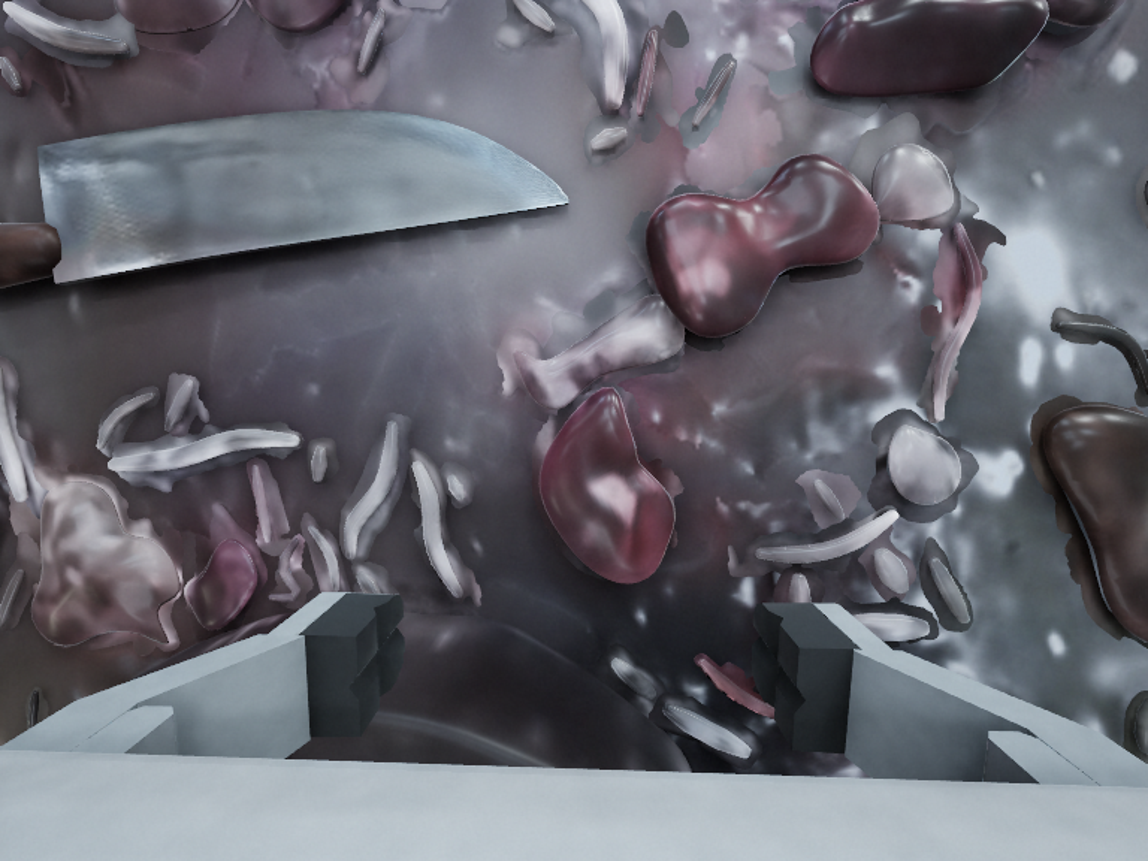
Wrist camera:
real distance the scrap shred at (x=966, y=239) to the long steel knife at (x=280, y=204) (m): 0.257
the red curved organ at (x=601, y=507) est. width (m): 0.055
